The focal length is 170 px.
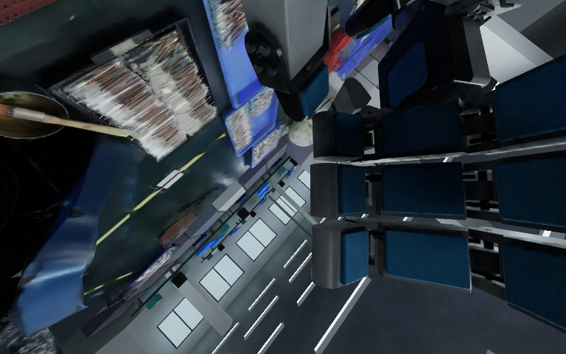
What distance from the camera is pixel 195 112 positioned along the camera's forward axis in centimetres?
41.9

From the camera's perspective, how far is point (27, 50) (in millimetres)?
197

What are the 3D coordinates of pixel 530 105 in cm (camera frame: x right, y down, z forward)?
(8.8, -2.5, 6.1)

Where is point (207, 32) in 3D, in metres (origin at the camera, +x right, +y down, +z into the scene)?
(-0.148, -0.284, 0.338)

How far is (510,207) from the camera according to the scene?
65 mm

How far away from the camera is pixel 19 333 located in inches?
22.79

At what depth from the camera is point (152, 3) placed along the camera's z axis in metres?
0.248

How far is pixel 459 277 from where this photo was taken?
0.243 feet

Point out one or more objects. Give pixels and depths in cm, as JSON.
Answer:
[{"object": "black tray", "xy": [120, 46], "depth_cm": 23.5}]

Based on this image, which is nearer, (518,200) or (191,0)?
(518,200)

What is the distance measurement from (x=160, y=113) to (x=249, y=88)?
294mm

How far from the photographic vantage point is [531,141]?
63 millimetres

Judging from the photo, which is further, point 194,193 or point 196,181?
point 194,193

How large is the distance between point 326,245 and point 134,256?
114.1cm

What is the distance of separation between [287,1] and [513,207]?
10.6 centimetres

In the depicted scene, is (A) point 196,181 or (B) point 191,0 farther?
(A) point 196,181

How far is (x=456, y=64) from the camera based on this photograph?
157 millimetres
